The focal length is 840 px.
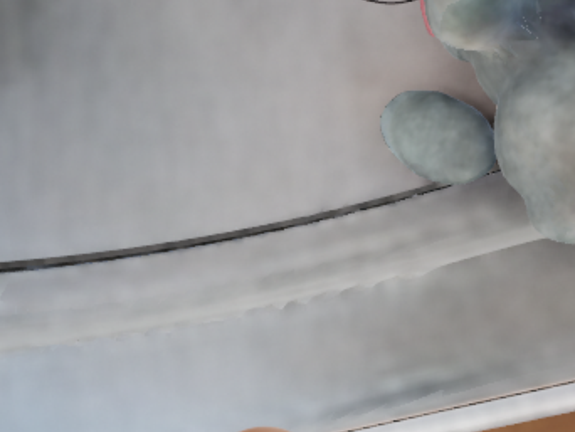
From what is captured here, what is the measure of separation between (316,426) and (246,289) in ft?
0.109

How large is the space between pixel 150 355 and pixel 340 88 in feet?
0.208

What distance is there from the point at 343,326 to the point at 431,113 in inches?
1.77

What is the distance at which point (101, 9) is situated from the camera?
16.2 cm

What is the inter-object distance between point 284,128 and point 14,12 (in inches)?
2.11

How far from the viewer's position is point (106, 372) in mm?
159

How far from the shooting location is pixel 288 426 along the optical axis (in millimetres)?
167

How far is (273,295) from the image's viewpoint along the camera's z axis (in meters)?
0.163

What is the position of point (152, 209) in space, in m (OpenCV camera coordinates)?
(-0.025, -0.001, 0.157)

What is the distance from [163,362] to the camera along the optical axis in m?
0.163

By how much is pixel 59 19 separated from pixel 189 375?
0.235 feet

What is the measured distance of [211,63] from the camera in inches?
6.48

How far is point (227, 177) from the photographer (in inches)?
6.35

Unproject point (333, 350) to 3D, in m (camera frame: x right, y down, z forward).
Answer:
(0.009, 0.027, 0.169)

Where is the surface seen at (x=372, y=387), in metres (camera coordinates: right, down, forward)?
(0.017, 0.035, 0.167)

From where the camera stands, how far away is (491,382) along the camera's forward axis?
6.55 inches

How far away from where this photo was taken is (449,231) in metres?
0.158
